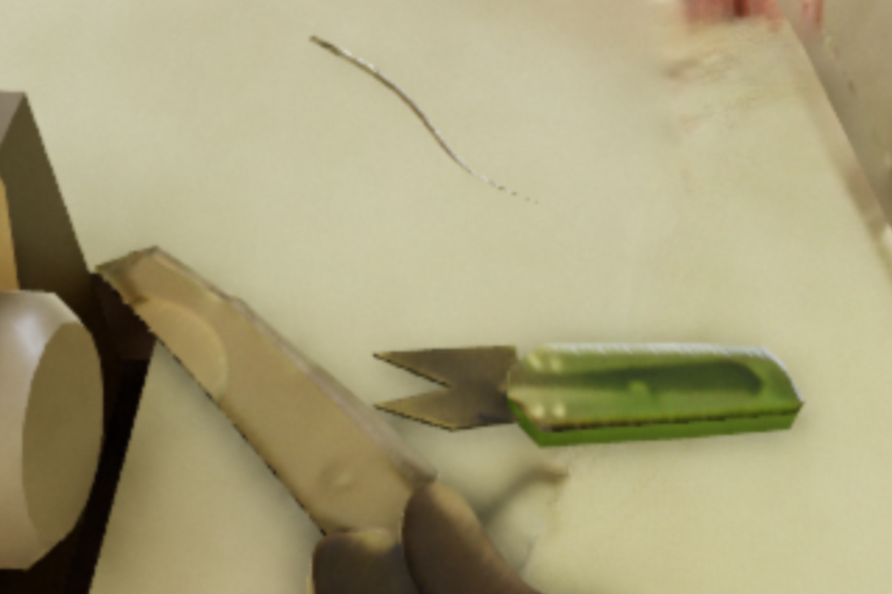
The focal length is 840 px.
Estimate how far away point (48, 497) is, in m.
0.17
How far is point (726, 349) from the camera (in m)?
0.22
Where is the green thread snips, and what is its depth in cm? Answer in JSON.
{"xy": [578, 411], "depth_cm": 21.1}
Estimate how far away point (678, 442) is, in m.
0.21
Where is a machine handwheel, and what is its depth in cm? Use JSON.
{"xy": [1, 408], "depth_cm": 15.2}
